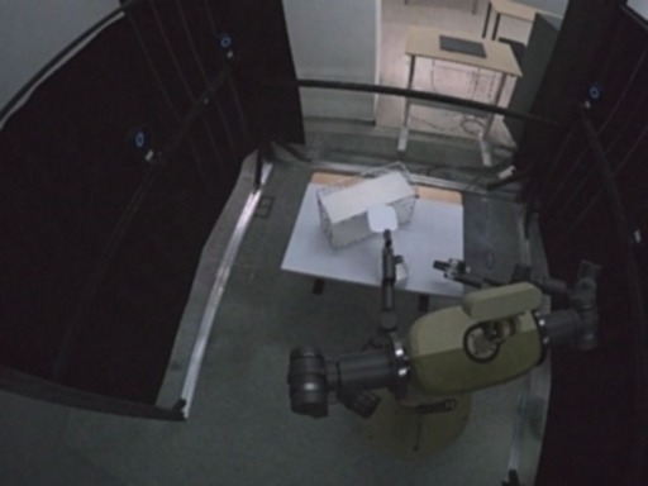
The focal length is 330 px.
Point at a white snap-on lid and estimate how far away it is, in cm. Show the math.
Position in the image: (382, 217)
Edge pixels: (367, 218), (396, 218)
Apparent size = 396 - 367 = 29 px
Actual size ≈ 11.5 cm
Depth = focal length * actual size / apparent size = 330 * 11.5 / 29 = 130.9 cm
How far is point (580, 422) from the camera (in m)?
1.026
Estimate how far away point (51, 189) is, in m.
0.846
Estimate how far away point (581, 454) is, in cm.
88.5
